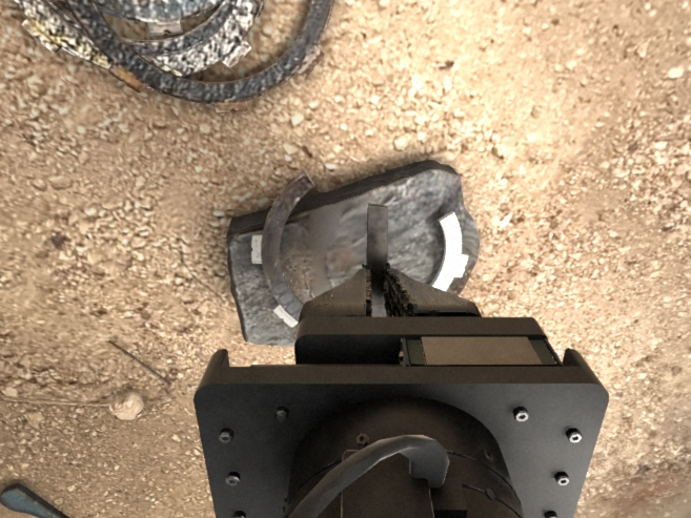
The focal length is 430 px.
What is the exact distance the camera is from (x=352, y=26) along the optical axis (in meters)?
0.195

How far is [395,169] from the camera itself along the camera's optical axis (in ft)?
0.780

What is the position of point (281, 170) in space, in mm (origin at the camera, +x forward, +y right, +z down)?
(235, -36, -50)

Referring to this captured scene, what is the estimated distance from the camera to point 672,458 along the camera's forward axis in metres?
0.429

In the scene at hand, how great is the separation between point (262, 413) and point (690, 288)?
335mm

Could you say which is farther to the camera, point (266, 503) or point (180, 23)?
point (180, 23)

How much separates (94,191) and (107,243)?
3.2cm

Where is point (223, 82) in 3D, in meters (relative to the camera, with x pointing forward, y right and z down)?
(0.199, -0.059, -0.086)

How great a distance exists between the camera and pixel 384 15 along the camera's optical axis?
19.3 cm

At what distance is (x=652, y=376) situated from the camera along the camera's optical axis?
362 mm

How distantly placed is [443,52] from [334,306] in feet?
0.491

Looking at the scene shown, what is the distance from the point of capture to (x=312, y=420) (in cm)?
11.3

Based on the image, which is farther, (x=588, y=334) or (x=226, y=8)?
(x=588, y=334)

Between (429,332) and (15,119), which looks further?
(15,119)

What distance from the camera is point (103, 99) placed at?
0.204m

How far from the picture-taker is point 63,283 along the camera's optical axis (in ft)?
0.842

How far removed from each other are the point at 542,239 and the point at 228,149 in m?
0.203
